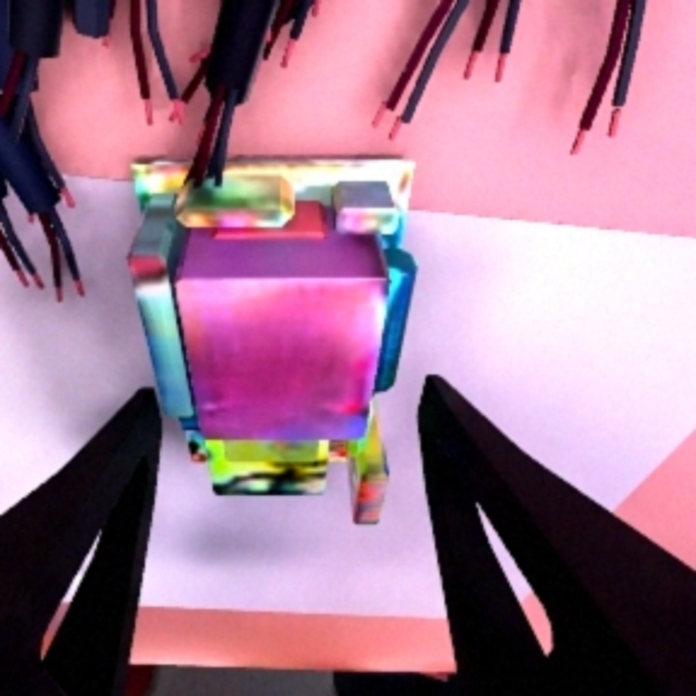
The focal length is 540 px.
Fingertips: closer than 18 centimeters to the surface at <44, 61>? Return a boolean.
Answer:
true
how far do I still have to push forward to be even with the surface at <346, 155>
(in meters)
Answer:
roughly 0.011 meters
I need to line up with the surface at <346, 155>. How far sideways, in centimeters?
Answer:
right: 1.0 centimeters
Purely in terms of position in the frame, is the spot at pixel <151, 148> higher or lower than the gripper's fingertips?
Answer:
higher
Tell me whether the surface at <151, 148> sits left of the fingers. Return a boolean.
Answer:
true
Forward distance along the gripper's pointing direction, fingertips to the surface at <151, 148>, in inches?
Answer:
roughly 0.4 inches
